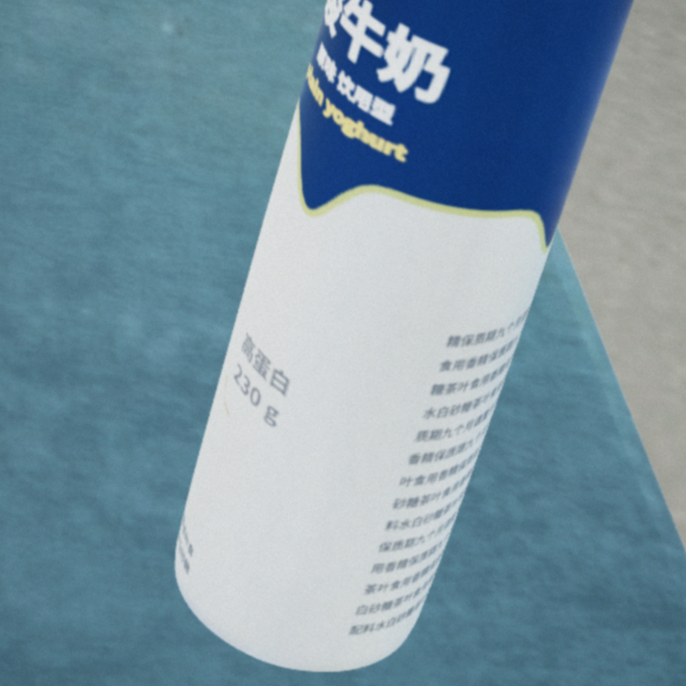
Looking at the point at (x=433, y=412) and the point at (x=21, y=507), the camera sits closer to the point at (x=433, y=412).
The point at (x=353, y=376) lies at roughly 37 cm from the camera.
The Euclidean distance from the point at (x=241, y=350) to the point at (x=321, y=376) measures 2 cm.
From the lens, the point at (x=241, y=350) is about 39 cm away.
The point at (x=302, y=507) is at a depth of 39 cm.
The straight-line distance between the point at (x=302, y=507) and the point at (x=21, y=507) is 30 cm.
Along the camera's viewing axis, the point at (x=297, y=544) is 39 cm out.
